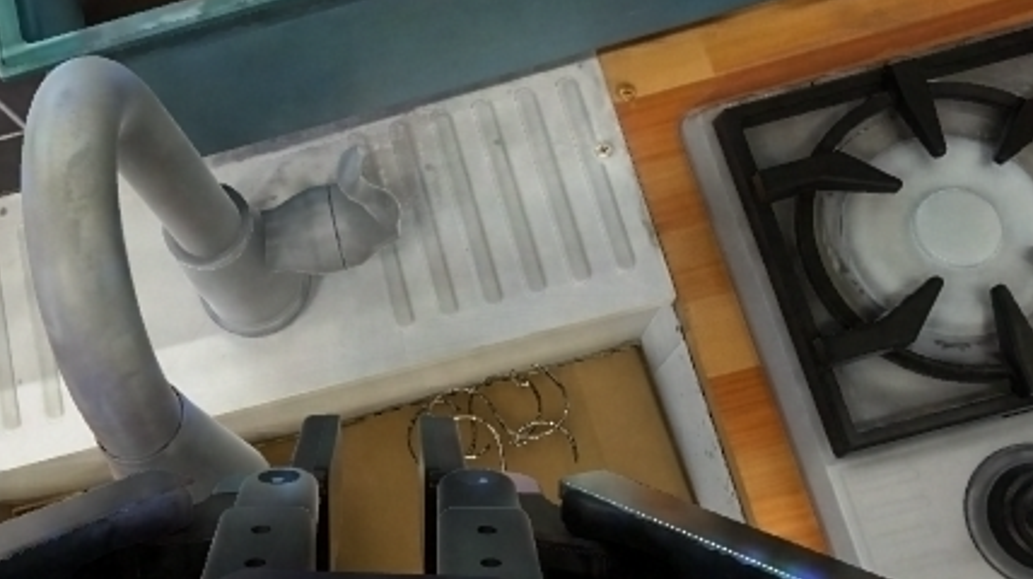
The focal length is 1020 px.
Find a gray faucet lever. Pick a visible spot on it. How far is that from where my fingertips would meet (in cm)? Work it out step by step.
Where the fingertips would meet: pixel (380, 473), depth ≈ 20.1 cm
Gray faucet lever: pixel (331, 215), depth ≈ 35.9 cm
Ahead = object depth − fingertip depth = 35.9 − 20.1 = 15.8 cm
Right of the fingertips ≈ -1.9 cm
Down from the fingertips ≈ -5.9 cm
Straight-line distance = √(ahead² + right² + down²) = √(15.8² + (-1.9)² + (-5.9)²) = 17.0 cm
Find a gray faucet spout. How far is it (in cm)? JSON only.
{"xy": [119, 112], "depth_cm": 22.3}
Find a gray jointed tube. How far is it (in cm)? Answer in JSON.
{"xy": [249, 312], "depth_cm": 39.1}
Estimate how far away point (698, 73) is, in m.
0.428
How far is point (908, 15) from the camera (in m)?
0.426
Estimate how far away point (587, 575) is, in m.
0.145
